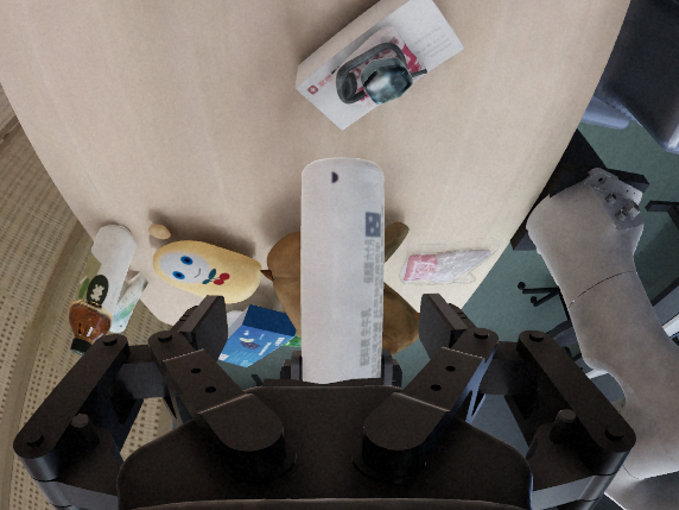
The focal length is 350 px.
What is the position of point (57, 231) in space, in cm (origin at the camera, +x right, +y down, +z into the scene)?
(-99.7, -6.1, 93.5)

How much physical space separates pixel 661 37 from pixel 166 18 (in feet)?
2.039

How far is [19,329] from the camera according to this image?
0.724m

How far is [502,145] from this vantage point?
0.359m

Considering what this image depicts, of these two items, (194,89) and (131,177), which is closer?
(194,89)

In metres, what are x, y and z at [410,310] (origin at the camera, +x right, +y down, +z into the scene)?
(0.081, 0.064, 0.387)

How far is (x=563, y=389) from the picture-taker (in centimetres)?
7.1

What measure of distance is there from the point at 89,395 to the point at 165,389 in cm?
3.2

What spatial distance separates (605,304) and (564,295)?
0.248ft

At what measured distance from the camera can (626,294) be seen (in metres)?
0.305

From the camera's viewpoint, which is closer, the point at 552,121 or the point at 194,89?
the point at 194,89

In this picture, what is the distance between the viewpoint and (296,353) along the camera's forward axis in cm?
20.5

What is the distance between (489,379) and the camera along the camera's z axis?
0.100m

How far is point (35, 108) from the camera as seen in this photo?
268 mm

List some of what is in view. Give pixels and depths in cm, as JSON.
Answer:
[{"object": "yellow plush toy", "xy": [217, 275], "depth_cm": 44.7}, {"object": "white bottle", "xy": [341, 288], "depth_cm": 18.2}, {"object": "white box", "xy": [407, 6], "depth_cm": 19.6}, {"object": "tea bottle", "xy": [94, 290], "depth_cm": 38.3}, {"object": "clear plastic bag", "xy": [431, 256], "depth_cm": 51.5}, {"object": "dark gadget", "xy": [389, 76], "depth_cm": 21.2}]

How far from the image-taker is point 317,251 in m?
0.186

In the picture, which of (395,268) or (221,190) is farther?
(395,268)

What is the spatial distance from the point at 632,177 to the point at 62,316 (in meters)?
1.414
